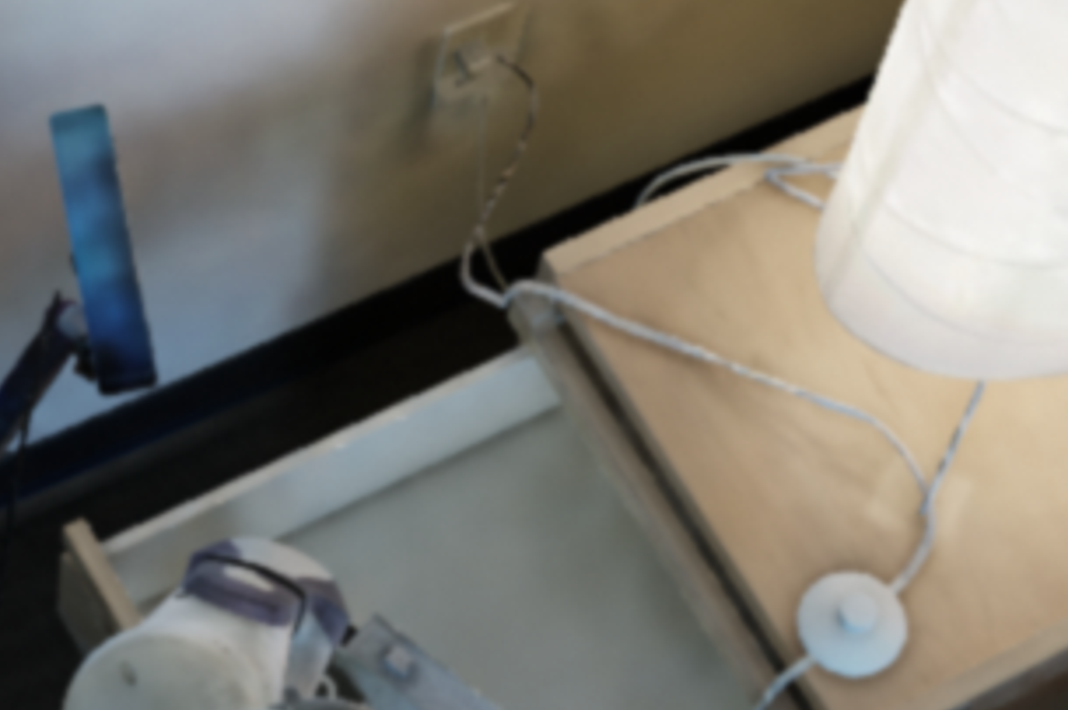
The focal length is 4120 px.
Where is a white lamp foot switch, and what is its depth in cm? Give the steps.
Pixel: (866, 613)
Endpoints: (798, 624), (906, 624)
Apparent size = 906 - 798 = 108 px
Real size ~ 6.9 cm
Distance from the camera = focal length * real size / apparent size = 4120 * 6.9 / 108 = 263.2 cm
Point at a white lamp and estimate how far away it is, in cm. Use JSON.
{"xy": [1055, 131], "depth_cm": 229.8}
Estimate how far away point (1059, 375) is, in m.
2.574
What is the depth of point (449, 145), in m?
3.202
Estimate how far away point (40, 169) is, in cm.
287.9
